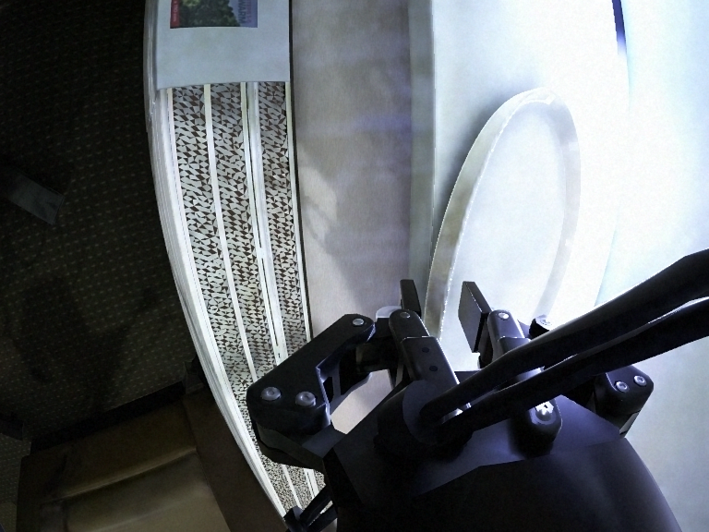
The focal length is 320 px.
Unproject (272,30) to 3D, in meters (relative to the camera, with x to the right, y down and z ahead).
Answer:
(-0.071, -0.205, 0.217)

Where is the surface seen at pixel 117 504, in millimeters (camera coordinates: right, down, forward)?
(-552, 557, 443)

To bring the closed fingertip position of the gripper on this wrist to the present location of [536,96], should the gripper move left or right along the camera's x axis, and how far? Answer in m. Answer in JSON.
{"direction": "right", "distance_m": 0.079}

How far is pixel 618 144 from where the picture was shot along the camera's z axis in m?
0.309

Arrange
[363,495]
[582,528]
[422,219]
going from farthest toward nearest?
1. [422,219]
2. [363,495]
3. [582,528]

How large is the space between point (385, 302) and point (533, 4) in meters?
0.276

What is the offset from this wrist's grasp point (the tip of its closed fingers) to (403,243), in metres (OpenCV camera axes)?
(-0.013, -0.030, 0.033)

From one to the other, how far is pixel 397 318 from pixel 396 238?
0.308 feet

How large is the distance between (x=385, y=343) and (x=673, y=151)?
0.464 m

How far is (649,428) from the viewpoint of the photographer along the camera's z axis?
325mm

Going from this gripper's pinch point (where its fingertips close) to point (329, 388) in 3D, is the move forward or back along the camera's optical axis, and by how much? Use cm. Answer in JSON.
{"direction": "back", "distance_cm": 6.3}

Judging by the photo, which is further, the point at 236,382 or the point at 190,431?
the point at 190,431

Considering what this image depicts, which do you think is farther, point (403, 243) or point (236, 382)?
point (236, 382)

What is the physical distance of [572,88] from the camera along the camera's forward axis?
0.252m

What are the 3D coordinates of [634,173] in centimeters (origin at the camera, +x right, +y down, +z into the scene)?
(38.6, -12.8, 30.4)

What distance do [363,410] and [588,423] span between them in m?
0.277

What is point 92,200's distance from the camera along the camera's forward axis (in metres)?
0.586

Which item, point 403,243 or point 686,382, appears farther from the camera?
point 686,382

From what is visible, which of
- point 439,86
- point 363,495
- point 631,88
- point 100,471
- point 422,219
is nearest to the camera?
point 363,495

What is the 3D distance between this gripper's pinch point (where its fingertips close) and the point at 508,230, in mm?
86

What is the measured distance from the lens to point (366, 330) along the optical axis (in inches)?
4.39

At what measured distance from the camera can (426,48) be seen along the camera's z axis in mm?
126

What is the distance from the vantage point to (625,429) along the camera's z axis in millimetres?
71

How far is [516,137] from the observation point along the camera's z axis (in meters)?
0.179

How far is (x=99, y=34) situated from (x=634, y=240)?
1146 mm

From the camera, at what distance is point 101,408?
0.715 m

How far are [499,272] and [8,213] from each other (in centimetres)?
98.7
